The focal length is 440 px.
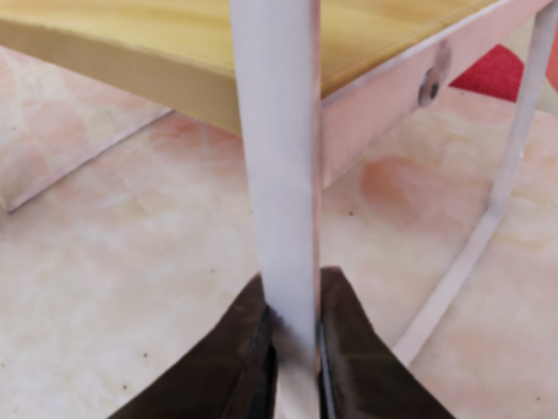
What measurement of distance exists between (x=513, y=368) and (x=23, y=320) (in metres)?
0.27

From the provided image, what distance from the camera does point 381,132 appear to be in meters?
0.06

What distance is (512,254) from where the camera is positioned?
24.2 cm

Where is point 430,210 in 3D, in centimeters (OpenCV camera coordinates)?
(9.7, 0.0, 27.5)

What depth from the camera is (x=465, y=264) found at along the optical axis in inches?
9.30

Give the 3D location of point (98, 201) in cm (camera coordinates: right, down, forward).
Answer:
(-12.8, -0.7, 29.9)

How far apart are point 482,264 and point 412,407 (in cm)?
21.6

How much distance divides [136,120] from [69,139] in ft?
0.21

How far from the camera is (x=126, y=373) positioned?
0.654 ft

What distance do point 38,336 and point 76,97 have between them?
11.84 inches

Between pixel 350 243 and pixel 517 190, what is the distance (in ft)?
0.45

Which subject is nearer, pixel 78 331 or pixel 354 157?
pixel 354 157

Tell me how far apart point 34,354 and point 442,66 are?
234 millimetres

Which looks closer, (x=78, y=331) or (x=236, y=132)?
(x=236, y=132)

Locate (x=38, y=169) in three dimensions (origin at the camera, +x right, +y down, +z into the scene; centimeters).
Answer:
(-20.3, -3.5, 33.7)

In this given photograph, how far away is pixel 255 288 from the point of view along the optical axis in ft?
0.29

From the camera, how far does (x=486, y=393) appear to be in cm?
17.8

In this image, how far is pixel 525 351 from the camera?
193 mm

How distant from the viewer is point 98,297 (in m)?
0.24

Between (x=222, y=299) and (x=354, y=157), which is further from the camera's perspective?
(x=222, y=299)

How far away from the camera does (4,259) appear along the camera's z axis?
0.26 metres
